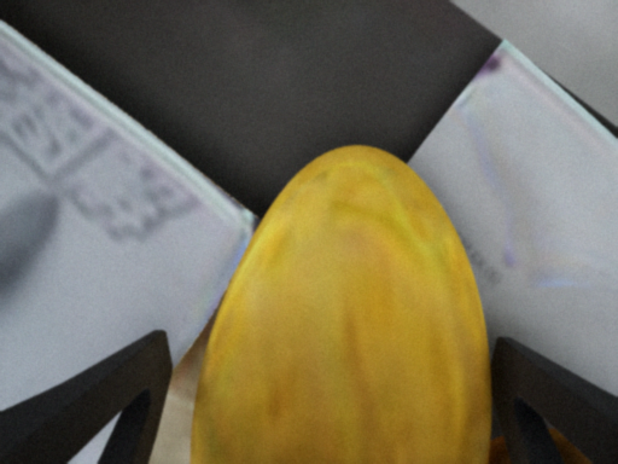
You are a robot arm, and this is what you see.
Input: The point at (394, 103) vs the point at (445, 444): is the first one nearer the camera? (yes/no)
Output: No
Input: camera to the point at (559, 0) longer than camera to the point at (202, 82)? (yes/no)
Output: Yes
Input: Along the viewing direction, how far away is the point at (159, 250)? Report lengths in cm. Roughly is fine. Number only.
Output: 13
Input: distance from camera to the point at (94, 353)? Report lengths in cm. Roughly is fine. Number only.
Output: 13
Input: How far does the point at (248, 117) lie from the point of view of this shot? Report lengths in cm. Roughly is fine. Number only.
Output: 15
